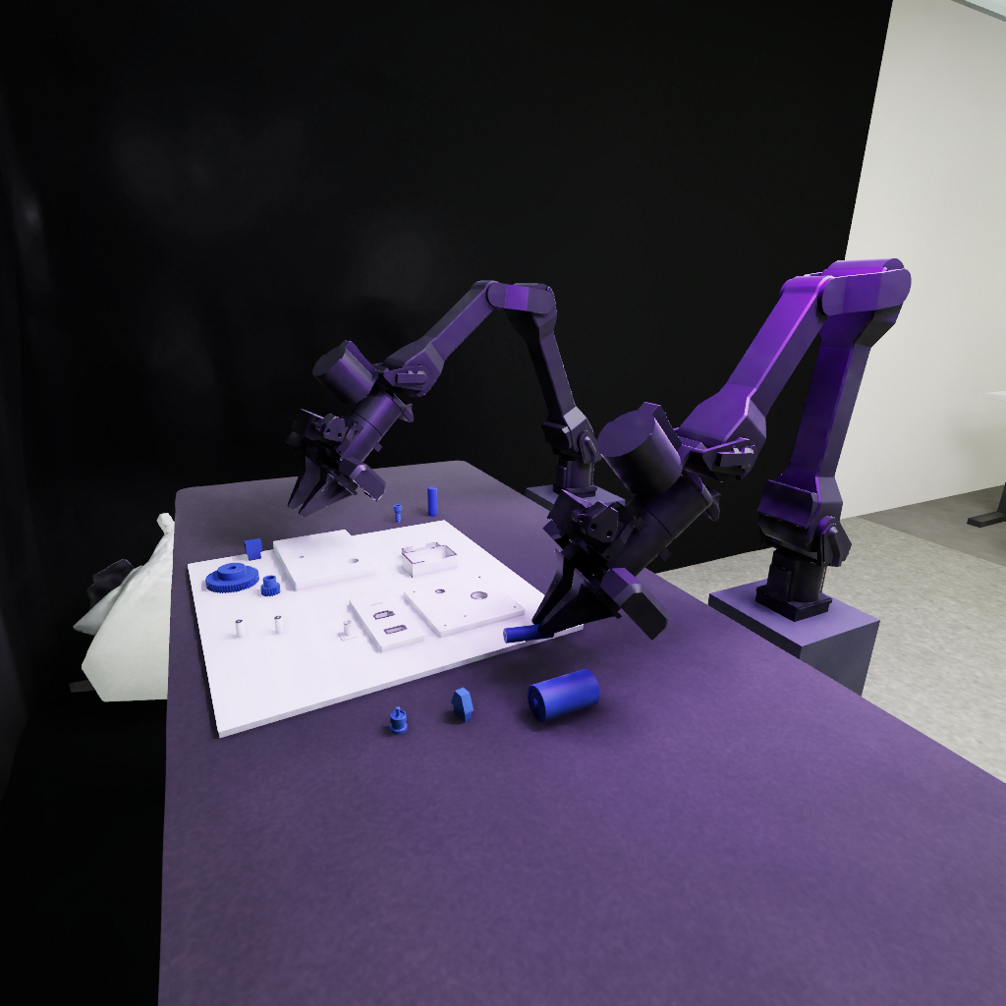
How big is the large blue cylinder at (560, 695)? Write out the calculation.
Real size ~ 6.6 cm
Edge pixels: (529, 706), (598, 683)
Size in the image = sqrt((598 - 529)**2 + (706 - 683)**2) = 73 px
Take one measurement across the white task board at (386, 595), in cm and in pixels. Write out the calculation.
Real size ~ 38.1 cm
Edge pixels: (203, 651), (500, 562)
Size in the image = sqrt((500 - 203)**2 + (651 - 562)**2) = 310 px
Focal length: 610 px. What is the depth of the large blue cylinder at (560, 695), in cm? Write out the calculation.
Depth = focal length * real size / size in the image = 610 * 6.6 / 73 = 55.2 cm
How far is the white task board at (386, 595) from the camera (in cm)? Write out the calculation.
Depth = focal length * real size / size in the image = 610 * 38.1 / 310 = 75.0 cm
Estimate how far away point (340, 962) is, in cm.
34.4
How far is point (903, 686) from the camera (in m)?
1.95
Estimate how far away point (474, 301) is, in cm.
90.3
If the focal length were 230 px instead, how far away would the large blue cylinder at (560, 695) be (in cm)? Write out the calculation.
Depth = focal length * real size / size in the image = 230 * 6.6 / 73 = 20.8 cm
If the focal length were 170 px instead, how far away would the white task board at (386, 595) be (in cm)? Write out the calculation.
Depth = focal length * real size / size in the image = 170 * 38.1 / 310 = 20.9 cm
